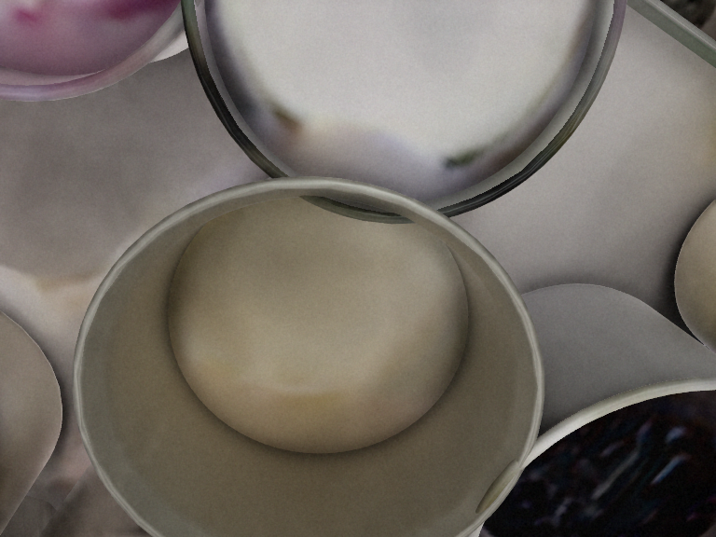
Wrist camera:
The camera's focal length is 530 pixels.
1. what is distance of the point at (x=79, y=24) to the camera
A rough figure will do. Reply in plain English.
Approximately 17 centimetres.
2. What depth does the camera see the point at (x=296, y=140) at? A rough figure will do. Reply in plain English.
The point at (x=296, y=140) sits about 17 centimetres away.
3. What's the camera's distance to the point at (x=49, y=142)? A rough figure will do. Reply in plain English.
Estimated at 25 centimetres.
